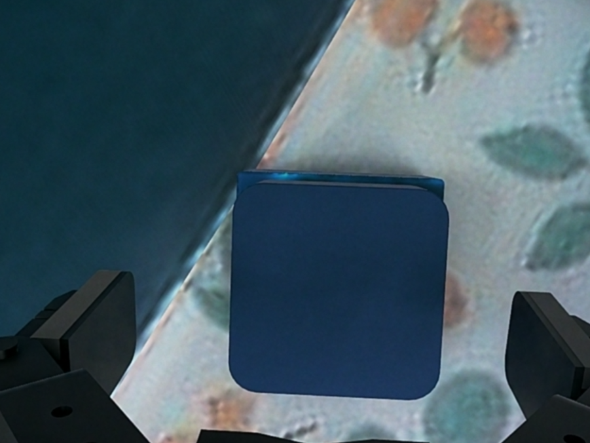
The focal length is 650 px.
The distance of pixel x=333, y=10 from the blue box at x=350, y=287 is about 4 inches.
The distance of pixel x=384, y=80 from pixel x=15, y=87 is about 5 inches.
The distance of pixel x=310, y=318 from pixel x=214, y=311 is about 3 inches.
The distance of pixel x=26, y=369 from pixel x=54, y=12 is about 7 inches.
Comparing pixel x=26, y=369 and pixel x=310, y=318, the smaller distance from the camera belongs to pixel x=26, y=369.
